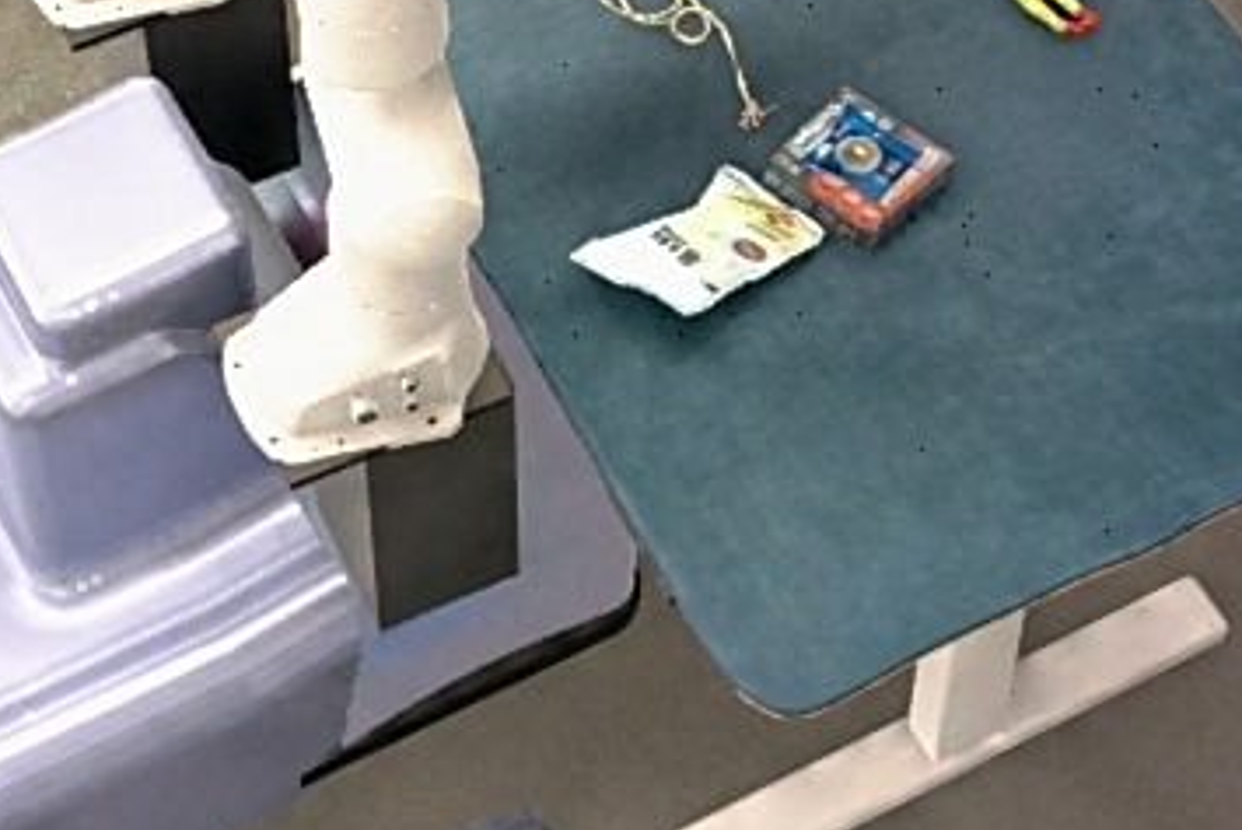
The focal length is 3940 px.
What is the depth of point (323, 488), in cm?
357.4
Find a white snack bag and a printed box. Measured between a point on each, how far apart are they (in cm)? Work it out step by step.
White snack bag: pixel (743, 211), depth ≈ 337.2 cm
Printed box: pixel (911, 190), depth ≈ 338.5 cm
Difference in the image plane ≈ 14.7 cm
Depth difference = 338.5 − 337.2 = 1.3 cm
Total distance = √(difference in the image plane² + depth difference²) = √(14.7² + 1.3²) = 14.8 cm
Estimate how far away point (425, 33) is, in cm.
292.4
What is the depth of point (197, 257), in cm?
340.1
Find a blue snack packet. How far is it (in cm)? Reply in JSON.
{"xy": [879, 159], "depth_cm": 339.8}
